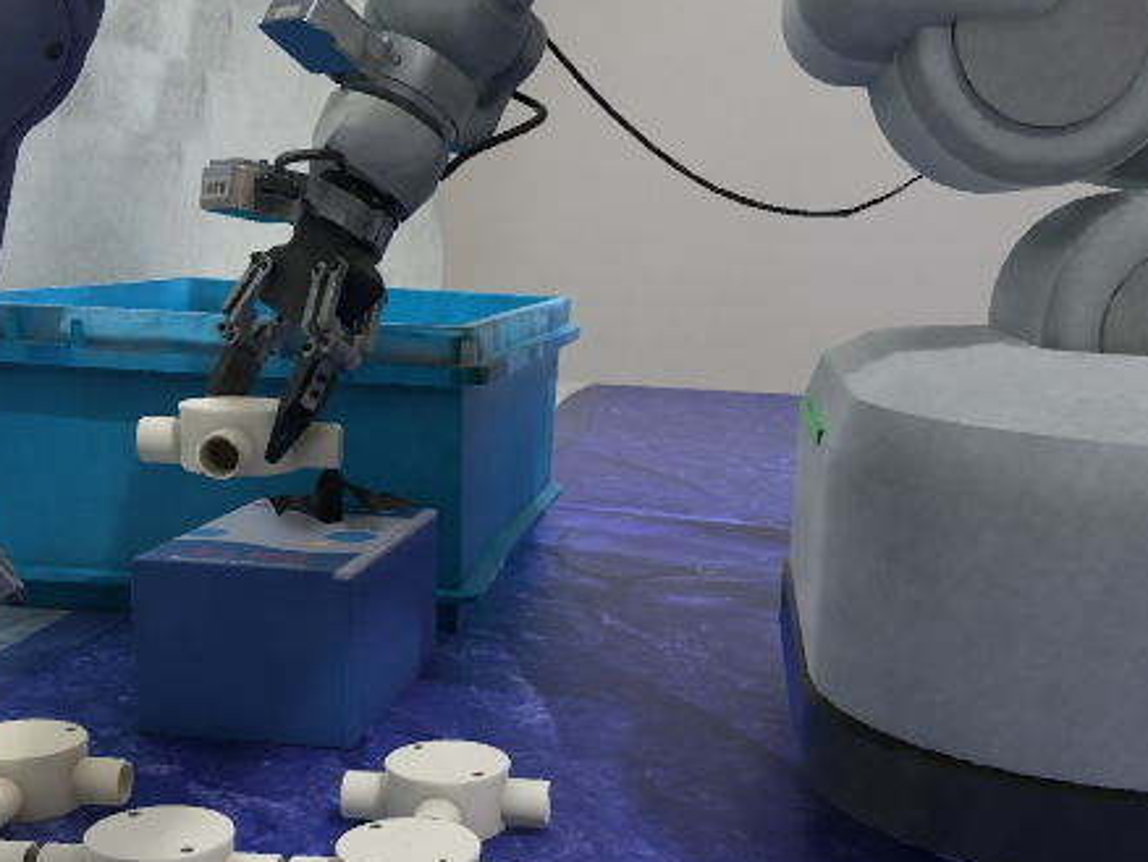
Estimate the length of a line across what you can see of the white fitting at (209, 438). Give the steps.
Actual size ~ 11.3 cm
Endpoints: (136, 443), (343, 429)
Size in the image = sqrt((343 - 136)**2 + (443 - 429)**2) = 207 px
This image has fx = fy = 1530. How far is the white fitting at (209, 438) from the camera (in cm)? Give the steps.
Depth = focal length * actual size / size in the image = 1530 * 11.3 / 207 = 83.5 cm
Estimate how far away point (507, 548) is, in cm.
135.2
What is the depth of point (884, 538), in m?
0.697
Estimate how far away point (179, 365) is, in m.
1.122
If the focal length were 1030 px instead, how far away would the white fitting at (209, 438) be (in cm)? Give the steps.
Depth = focal length * actual size / size in the image = 1030 * 11.3 / 207 = 56.2 cm
